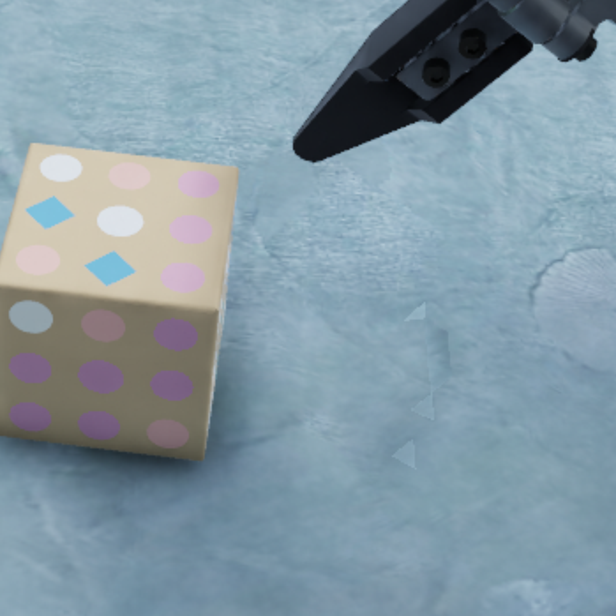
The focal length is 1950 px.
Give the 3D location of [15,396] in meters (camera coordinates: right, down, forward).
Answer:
(-0.076, 0.023, 0.500)

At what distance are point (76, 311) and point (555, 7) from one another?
160 millimetres

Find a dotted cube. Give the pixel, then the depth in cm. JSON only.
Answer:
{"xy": [126, 240], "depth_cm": 48.9}

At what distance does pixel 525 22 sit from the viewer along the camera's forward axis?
1.212ft

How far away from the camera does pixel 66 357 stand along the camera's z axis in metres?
0.49

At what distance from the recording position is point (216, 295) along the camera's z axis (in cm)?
47.8

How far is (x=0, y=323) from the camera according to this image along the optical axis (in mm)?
483

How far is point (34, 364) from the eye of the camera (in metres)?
0.49

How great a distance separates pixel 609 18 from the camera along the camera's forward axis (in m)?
0.37

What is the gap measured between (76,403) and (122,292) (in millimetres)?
40

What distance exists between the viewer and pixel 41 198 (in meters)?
0.50

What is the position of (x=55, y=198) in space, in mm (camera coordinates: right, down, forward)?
(-65, -28, 498)

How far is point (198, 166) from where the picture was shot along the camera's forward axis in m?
0.51
